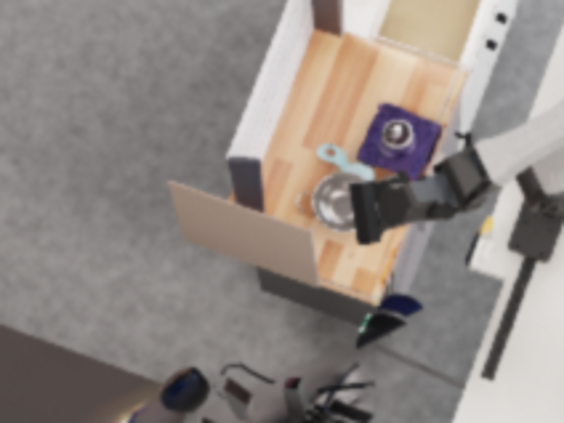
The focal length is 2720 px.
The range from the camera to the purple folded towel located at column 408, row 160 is 4.3 m.
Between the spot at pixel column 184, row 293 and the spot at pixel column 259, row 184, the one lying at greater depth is the spot at pixel column 184, row 293.
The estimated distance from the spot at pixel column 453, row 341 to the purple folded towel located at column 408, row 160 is 0.6 m.
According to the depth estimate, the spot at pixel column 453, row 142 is 4.6 m from the camera.
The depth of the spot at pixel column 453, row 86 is 4.3 m.
